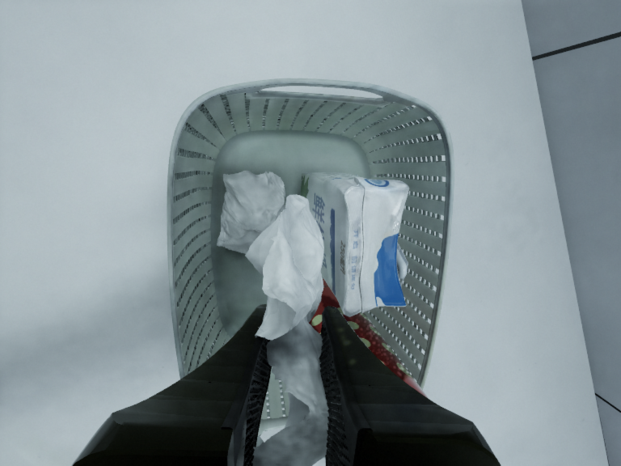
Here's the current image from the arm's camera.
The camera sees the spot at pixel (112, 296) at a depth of 25.0 cm.
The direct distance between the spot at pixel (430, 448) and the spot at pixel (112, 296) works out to 26.4 cm.
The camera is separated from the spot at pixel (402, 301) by 17.4 cm.
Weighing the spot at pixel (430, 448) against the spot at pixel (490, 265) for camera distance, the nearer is the spot at pixel (430, 448).
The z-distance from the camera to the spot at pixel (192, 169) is 19.3 cm.
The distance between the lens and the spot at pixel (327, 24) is 23.3 cm.
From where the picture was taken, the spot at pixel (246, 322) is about 10.1 cm away.
